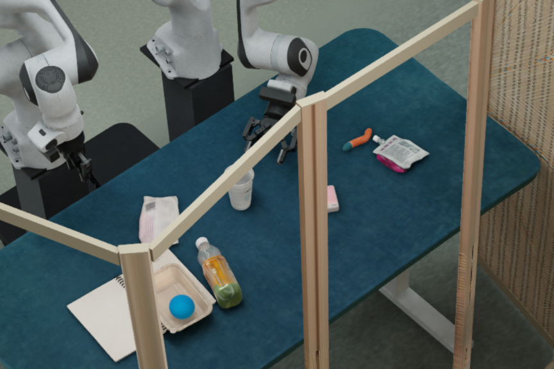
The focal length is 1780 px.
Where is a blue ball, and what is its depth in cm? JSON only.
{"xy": [181, 303], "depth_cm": 422.2}
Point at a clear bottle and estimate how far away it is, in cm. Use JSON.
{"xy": [232, 291], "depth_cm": 424.2}
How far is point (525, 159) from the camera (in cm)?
455.4
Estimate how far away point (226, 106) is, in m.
4.942
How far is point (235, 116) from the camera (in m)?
4.715
